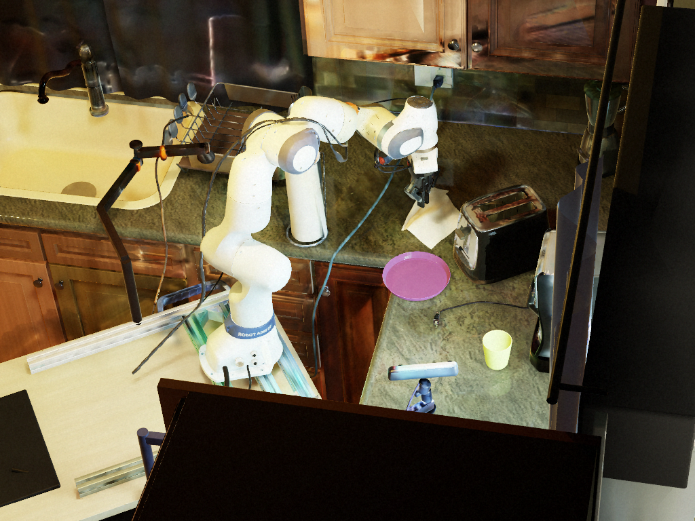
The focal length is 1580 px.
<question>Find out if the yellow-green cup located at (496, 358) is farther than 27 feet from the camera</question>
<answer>No.</answer>
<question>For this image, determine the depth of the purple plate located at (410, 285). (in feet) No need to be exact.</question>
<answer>14 feet.</answer>
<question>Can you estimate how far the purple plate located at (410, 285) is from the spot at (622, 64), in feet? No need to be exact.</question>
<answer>3 feet.</answer>
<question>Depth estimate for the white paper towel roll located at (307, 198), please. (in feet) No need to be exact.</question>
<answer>14 feet.</answer>
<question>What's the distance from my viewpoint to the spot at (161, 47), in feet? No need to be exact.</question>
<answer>16 feet.</answer>
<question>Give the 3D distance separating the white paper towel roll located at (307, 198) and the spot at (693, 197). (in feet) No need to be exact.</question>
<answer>6 feet.</answer>
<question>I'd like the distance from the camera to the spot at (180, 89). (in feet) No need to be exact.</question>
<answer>16 feet.</answer>
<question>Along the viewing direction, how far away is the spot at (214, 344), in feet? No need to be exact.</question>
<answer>14 feet.</answer>
